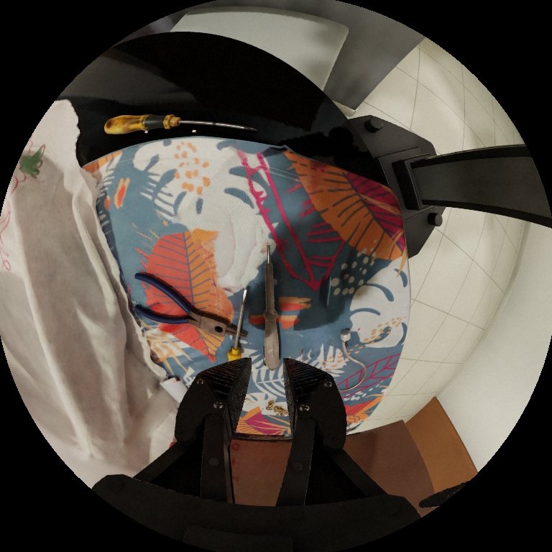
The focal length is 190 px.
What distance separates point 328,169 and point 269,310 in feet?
0.432

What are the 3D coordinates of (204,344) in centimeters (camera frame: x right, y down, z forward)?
(-8.0, 7.7, 19.9)

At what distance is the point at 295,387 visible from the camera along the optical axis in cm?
9.7

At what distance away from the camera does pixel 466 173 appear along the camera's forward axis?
24.5 centimetres

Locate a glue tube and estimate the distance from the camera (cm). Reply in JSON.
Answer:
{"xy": [175, 384], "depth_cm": 21.9}

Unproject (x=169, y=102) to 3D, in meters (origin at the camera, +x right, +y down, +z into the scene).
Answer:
(-0.102, -0.167, 0.114)

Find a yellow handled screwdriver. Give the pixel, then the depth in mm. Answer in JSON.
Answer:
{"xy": [236, 355], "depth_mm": 188}

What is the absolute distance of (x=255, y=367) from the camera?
209mm

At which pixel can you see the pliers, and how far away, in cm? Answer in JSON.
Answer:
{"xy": [207, 320], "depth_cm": 17.7}

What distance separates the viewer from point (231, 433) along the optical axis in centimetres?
8.0

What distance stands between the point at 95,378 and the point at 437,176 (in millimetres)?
770

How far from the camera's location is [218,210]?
151mm

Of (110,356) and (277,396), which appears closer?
(110,356)

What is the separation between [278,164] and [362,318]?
16.6 centimetres

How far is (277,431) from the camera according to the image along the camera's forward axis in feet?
0.881

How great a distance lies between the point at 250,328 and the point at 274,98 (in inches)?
8.61

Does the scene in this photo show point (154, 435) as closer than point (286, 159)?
No

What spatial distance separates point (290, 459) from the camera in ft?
0.153

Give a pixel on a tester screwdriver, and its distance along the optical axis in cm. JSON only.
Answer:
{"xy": [273, 345], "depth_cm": 17.9}

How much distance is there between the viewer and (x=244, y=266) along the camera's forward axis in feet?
0.550
